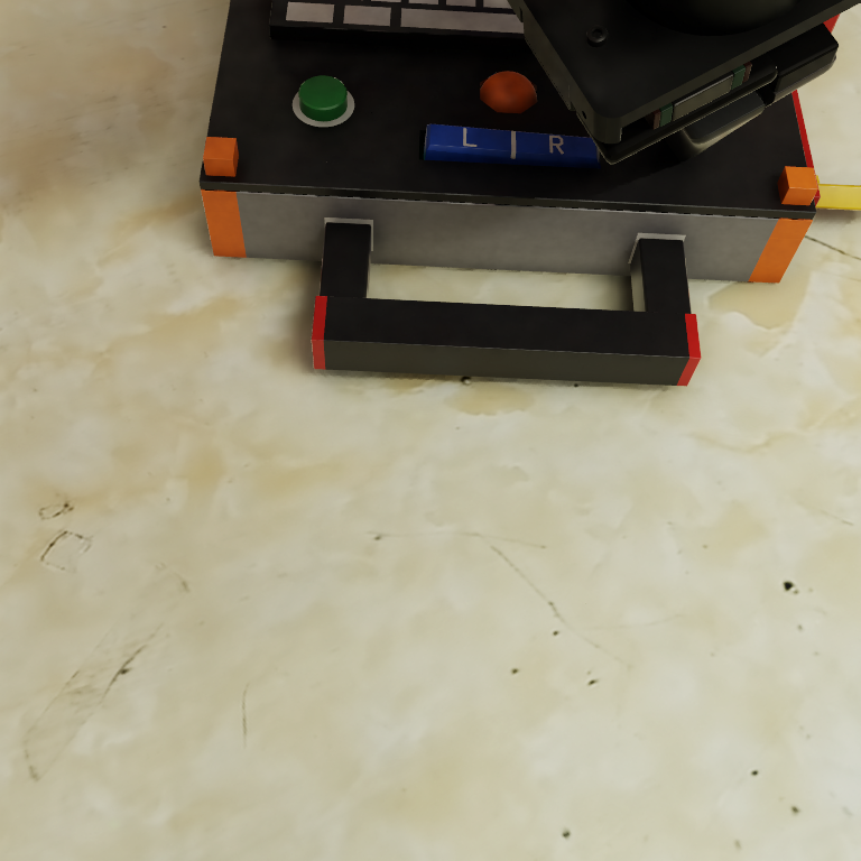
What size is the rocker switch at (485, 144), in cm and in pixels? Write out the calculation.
Actual size ≈ 6.0 cm
Endpoints: (425, 141), (598, 151)
Size in pixels = √((598 − 425)² + (151 − 141)²) = 173 px
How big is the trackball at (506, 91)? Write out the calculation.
Actual size ≈ 2.0 cm
Endpoints: (479, 91), (535, 91)
Size in pixels = 535 − 479 = 56 px
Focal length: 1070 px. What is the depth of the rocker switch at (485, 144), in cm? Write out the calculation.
Depth = focal length × actual size / size in pixels = 1070 × 6.0 / 173 = 37.1 cm
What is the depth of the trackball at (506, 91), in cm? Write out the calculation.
Depth = focal length × actual size / size in pixels = 1070 × 2.0 / 56 = 38.2 cm
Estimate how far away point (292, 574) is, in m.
0.33
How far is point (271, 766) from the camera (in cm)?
30.4
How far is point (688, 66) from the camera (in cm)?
27.2
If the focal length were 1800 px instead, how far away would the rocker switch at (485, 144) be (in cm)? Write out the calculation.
Depth = focal length × actual size / size in pixels = 1800 × 6.0 / 173 = 62.4 cm
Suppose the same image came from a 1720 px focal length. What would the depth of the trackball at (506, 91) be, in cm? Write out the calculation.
Depth = focal length × actual size / size in pixels = 1720 × 2.0 / 56 = 61.4 cm
